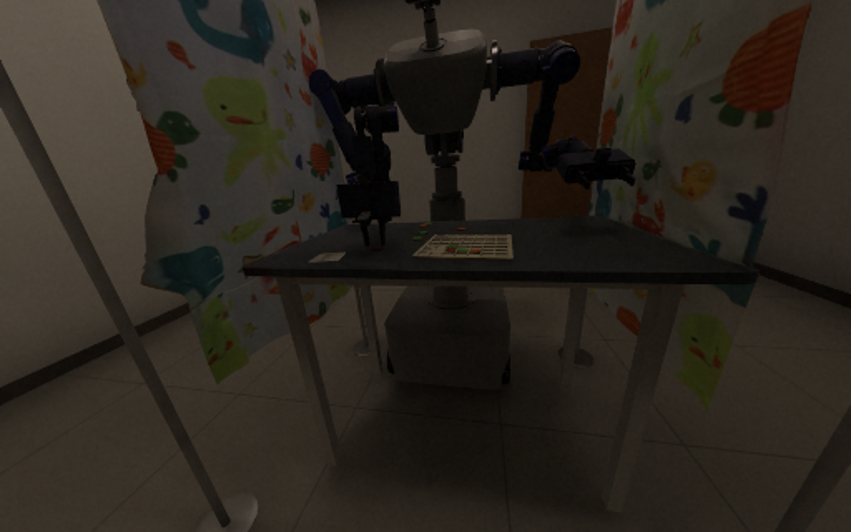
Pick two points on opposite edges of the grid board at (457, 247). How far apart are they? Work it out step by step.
Actual size ≈ 22.5 cm
Edges: (422, 247), (511, 247)
Apparent size = 511 - 422 = 89 px
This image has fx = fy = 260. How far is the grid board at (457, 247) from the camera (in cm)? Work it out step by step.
Depth = focal length × actual size / apparent size = 260 × 22.5 / 89 = 65.7 cm
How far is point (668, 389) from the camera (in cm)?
110.2
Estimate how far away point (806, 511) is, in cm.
40.1
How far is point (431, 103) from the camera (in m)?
0.902
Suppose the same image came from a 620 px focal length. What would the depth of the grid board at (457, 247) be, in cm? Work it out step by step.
Depth = focal length × actual size / apparent size = 620 × 22.5 / 89 = 156.7 cm
